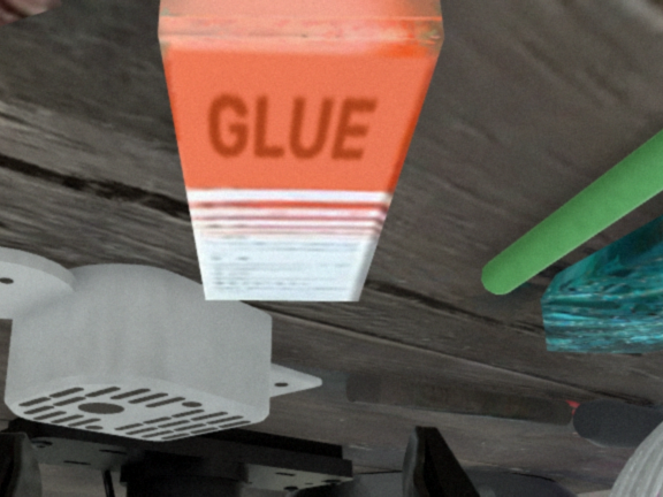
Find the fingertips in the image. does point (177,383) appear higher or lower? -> higher
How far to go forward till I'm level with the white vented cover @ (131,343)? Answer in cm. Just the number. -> 7.2
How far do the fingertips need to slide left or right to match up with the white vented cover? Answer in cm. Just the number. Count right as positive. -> -2.9
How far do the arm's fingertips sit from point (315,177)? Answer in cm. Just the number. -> 5.1
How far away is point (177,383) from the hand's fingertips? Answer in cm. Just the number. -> 9.8
